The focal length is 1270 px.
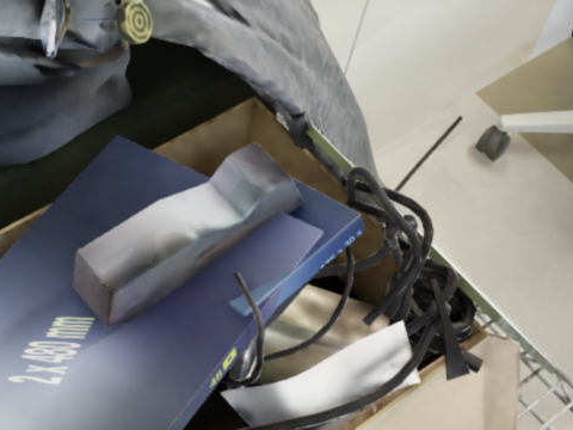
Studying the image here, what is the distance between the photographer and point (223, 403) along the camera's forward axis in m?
0.898

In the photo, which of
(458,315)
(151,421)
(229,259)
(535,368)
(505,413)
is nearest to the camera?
(151,421)

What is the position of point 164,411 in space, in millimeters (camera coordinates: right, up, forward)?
(-70, -113, 732)

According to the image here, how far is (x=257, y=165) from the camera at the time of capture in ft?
2.576

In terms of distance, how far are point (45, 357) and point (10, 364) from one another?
0.022 m

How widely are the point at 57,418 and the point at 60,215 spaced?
0.497ft

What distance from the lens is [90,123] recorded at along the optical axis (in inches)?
35.98

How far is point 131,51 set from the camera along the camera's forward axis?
0.978m

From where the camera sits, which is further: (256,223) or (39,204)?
(39,204)

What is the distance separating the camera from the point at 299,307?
2.798ft

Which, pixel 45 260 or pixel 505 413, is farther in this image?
pixel 505 413

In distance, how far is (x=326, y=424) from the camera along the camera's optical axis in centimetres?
84.5

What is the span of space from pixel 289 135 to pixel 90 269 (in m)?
0.262

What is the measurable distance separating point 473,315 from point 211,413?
0.640 feet

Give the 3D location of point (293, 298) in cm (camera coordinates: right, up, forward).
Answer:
(0.4, -5.3, 82.1)

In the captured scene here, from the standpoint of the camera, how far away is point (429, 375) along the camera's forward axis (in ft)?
2.781

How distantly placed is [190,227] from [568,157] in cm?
161.2

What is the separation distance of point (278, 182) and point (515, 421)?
0.971ft

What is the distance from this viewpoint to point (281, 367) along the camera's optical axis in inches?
34.93

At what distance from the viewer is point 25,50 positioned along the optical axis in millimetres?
826

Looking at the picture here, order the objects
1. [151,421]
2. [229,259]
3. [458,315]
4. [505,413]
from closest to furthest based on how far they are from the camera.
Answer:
[151,421] → [229,259] → [458,315] → [505,413]

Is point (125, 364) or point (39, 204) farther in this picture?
point (39, 204)

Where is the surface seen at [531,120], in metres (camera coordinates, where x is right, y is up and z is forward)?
(0.419, 0.162, 2.174)
